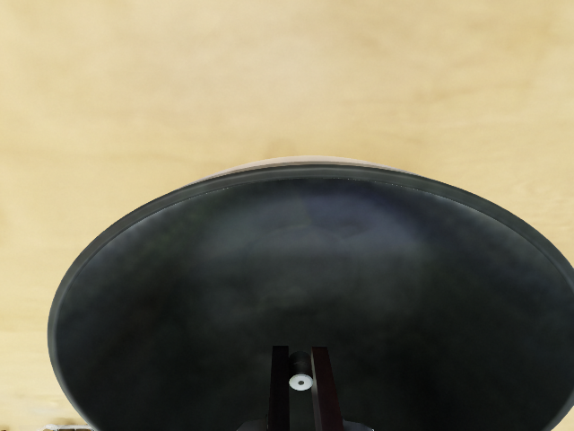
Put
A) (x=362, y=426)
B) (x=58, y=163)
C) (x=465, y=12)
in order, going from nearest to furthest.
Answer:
1. (x=362, y=426)
2. (x=465, y=12)
3. (x=58, y=163)

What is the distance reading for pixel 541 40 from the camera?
108mm

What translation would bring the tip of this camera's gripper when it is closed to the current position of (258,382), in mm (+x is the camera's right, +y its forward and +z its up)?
(-26, 54, -52)

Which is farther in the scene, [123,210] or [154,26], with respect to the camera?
[123,210]

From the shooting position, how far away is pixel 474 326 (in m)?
0.104

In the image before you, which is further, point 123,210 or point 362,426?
point 123,210

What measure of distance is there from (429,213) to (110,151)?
0.172 metres

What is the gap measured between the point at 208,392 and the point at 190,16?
210 millimetres

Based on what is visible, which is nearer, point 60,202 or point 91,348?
point 91,348

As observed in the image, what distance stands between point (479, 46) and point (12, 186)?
0.911 feet

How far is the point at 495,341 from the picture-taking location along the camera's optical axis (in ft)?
0.310

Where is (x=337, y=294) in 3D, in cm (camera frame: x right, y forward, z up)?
(3.7, 15.5, -5.7)

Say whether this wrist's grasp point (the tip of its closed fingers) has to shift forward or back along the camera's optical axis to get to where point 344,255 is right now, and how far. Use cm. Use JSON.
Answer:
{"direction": "forward", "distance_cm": 4.4}

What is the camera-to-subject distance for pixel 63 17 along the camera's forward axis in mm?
105

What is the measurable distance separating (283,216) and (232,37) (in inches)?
3.75

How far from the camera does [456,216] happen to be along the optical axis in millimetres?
76

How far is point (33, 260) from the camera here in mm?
151

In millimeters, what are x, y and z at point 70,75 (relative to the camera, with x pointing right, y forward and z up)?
(-114, 113, 73)

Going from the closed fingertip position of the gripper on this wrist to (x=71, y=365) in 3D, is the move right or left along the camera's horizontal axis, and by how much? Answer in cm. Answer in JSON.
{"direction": "left", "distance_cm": 8.3}

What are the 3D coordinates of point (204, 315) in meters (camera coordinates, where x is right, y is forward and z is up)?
(-0.056, 0.147, -0.068)

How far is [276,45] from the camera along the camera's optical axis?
109mm

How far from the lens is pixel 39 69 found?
0.112m

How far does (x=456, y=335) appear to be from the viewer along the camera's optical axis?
0.374 feet

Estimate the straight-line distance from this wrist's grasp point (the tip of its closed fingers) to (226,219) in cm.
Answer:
7.9

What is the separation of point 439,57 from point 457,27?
0.045 feet

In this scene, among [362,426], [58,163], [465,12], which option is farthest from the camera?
[58,163]

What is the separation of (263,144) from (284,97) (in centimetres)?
2.7
